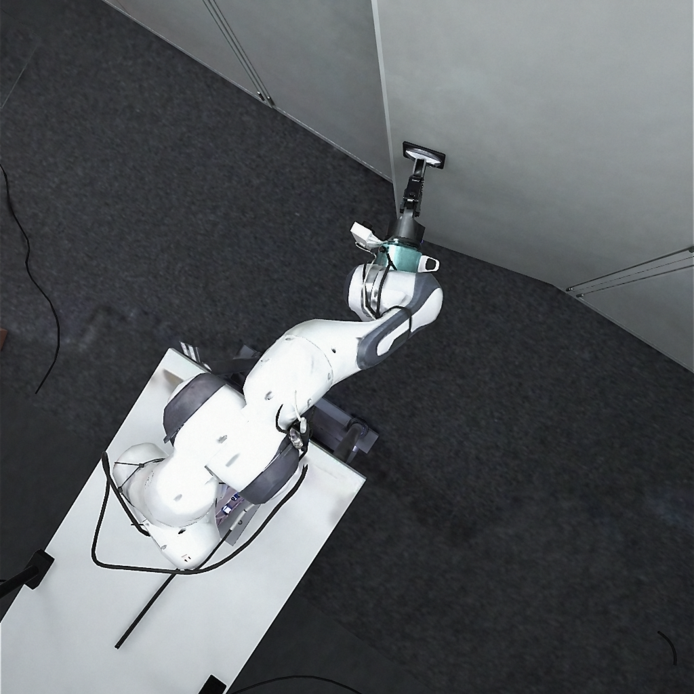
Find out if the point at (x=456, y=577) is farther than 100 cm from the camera Yes.
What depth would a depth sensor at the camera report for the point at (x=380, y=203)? 214 cm.
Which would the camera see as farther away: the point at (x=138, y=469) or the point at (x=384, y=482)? The point at (x=384, y=482).
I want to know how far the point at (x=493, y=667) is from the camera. 212 cm.
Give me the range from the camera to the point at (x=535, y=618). 210 cm.
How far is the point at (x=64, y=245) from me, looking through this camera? 228 cm.
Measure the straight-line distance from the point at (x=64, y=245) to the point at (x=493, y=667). 231 cm.
